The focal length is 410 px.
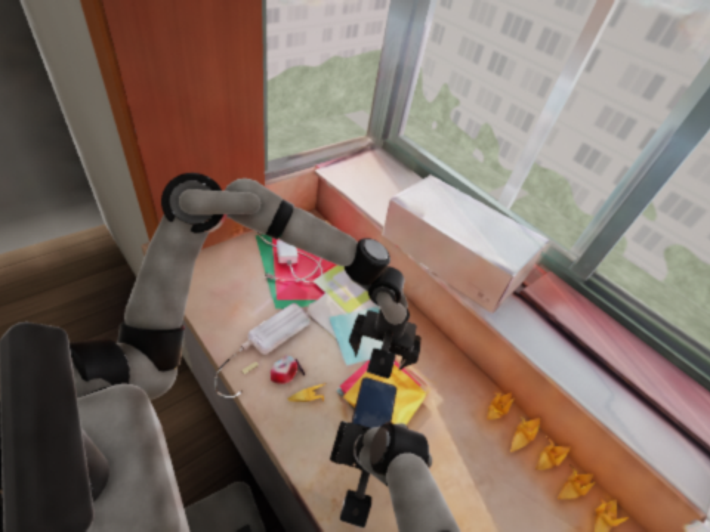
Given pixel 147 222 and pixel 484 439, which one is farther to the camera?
pixel 147 222

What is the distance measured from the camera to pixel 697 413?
2.718 feet

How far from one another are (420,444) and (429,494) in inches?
3.64

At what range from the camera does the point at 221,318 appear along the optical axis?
104.8 cm

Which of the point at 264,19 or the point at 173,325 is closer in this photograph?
the point at 173,325

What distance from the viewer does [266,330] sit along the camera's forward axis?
1006 millimetres

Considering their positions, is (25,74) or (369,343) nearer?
(369,343)

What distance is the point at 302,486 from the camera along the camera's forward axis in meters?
0.81

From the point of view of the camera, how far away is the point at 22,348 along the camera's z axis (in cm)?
32.9

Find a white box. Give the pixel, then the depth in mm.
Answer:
(493,241), 927 mm

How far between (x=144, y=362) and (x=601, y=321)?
3.194ft

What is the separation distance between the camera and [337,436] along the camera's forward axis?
0.71 meters

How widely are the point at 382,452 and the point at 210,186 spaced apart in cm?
43.9

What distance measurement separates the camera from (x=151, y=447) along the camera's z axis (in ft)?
1.42

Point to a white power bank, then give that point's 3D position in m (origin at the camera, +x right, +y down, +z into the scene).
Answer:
(265,340), at (-0.213, 0.178, 0.984)

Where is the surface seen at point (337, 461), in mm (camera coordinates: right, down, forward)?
(-27, 322, 671)

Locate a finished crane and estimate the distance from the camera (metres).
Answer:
(528, 433), 0.921 metres

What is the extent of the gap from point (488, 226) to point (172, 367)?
28.65 inches

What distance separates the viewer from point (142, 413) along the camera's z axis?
0.46m

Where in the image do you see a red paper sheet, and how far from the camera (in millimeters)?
(293, 288), 1141 millimeters

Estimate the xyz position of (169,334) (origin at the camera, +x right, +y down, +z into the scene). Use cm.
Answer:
(-26.8, 9.9, 59.9)
